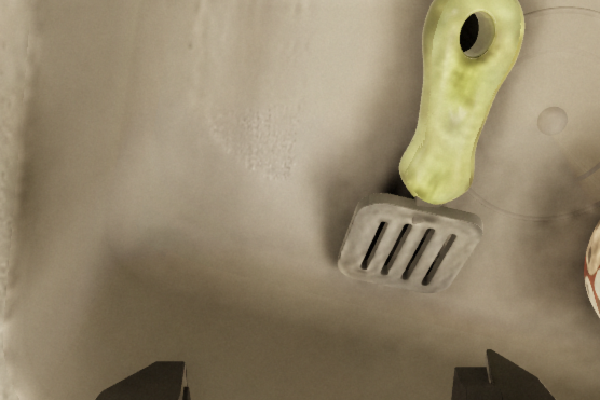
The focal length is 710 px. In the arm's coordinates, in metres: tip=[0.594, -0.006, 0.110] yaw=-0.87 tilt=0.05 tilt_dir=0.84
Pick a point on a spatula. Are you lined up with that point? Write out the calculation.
Spatula: pixel (442, 175)
Spot straight below the gripper: (340, 166)
Error right in the picture ≈ 0.025 m
Error up in the picture ≈ 0.005 m
Picture right, in the arm's axes = (cos(yaw), sin(yaw)) = (cos(-0.87), sin(-0.87)) = (0.645, -0.764)
Picture up, in the arm's axes = (-sin(yaw), cos(yaw)) = (0.764, 0.645)
Move = error right × picture right + error up × picture up = 0.025 × (0.645, -0.764) + 0.005 × (0.764, 0.645) = (0.020, -0.016) m
New position = tip + move = (0.594, -0.006) + (0.020, -0.016) = (0.614, -0.022) m
Length of the move = √(0.020² + (-0.016)²) = 0.026 m
Lined up (within 0.02 m)? 0.026 ≥ 0.02, so no
